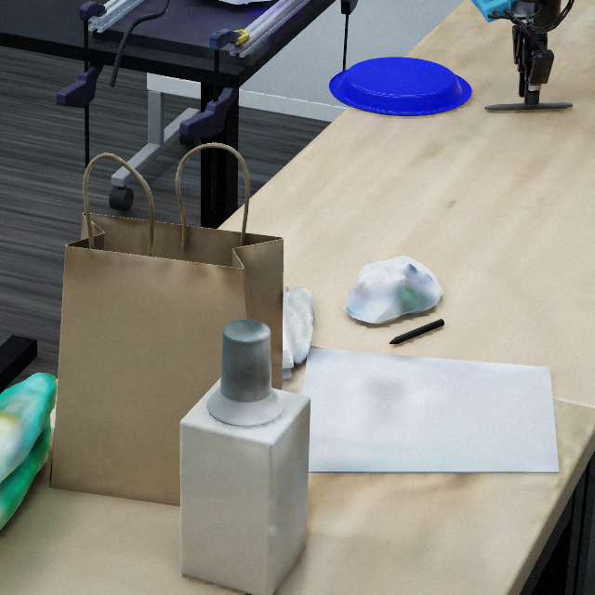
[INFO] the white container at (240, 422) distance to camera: 1.81m
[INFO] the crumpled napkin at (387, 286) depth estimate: 2.39m
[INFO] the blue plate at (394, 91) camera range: 2.99m
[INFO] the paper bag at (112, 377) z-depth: 1.98m
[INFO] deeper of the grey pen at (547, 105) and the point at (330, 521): the grey pen at (547, 105)
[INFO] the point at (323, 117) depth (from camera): 4.90m
